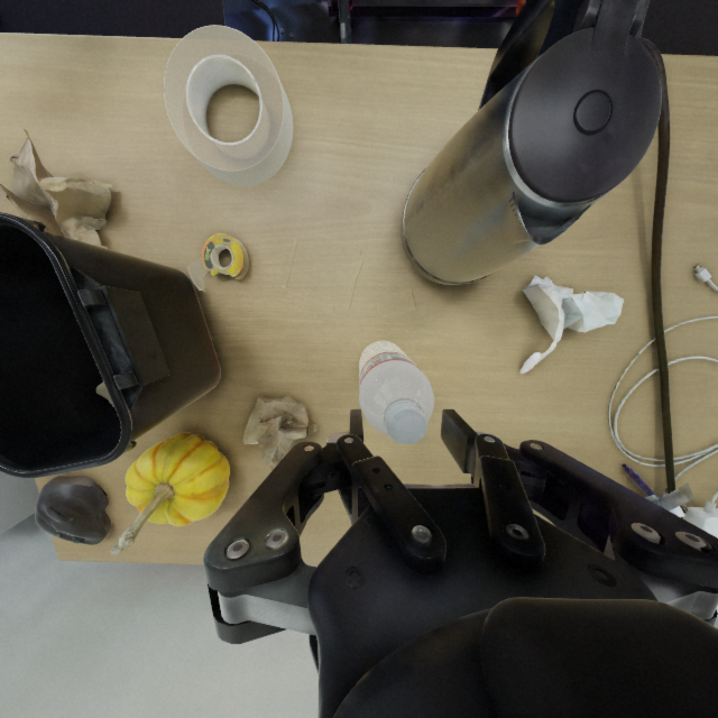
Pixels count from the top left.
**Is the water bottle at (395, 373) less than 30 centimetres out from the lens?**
yep

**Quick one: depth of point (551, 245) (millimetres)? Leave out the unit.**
315

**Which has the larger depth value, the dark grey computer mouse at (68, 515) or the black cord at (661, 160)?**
dark grey computer mouse

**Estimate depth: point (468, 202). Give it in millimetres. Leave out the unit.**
173

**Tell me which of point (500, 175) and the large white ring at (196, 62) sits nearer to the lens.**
point (500, 175)

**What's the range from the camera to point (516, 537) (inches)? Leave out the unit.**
2.5

